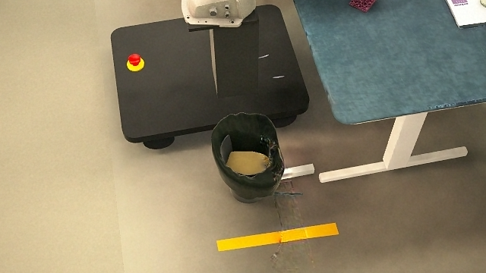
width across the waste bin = 0.7 feet.
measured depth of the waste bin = 7.2 feet.
